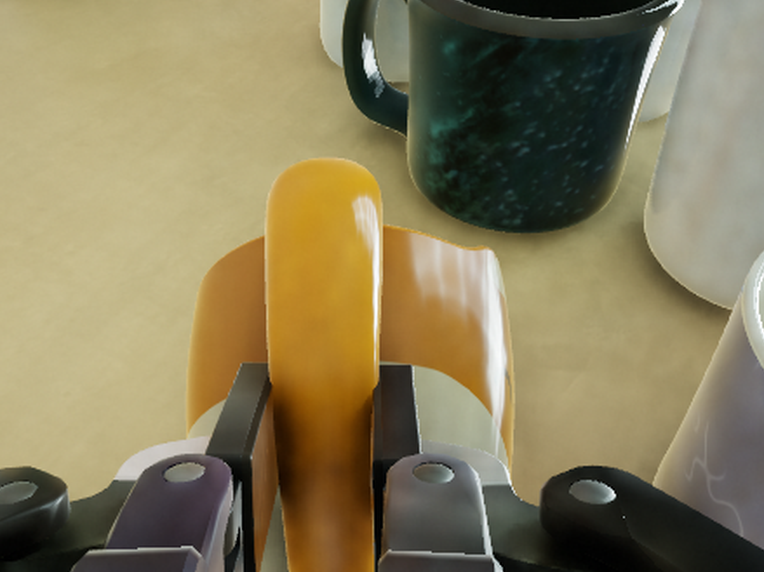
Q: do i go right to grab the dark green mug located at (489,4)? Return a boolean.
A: true
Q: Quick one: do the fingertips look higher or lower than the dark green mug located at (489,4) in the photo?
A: lower
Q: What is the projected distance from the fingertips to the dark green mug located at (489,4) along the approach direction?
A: around 22.5 cm
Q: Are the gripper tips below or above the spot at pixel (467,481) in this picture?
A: above
